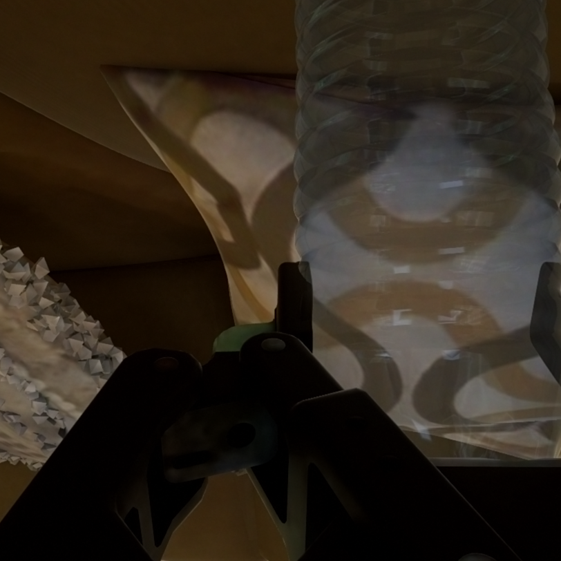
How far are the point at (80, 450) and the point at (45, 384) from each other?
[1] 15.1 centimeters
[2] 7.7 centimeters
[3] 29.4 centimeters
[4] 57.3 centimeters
4
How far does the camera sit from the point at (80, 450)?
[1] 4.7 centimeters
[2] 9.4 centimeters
2
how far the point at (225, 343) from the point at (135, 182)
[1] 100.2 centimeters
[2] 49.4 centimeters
2
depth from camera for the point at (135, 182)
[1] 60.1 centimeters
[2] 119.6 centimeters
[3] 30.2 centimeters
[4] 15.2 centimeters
1
